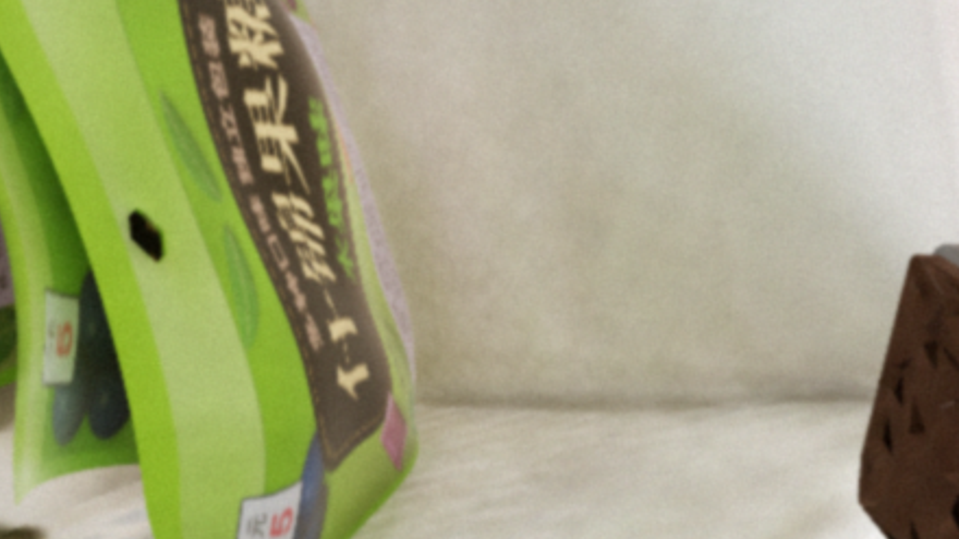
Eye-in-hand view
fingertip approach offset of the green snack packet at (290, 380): 0.040 m
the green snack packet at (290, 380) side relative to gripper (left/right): left
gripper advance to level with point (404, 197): 0.159 m
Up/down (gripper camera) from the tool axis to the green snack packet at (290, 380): down
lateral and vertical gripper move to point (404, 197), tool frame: left by 0.008 m, down by 0.020 m
